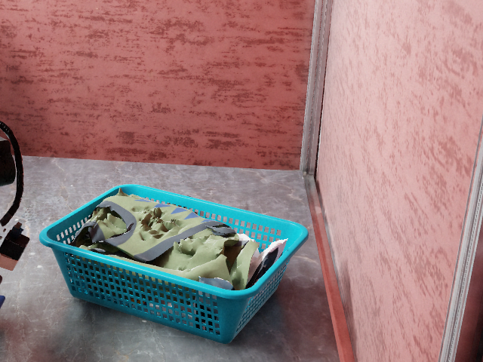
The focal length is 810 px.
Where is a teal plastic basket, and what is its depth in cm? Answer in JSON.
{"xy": [229, 313], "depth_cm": 110.4}
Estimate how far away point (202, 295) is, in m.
1.12
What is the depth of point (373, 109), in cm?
107.6
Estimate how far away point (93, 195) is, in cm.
161.3
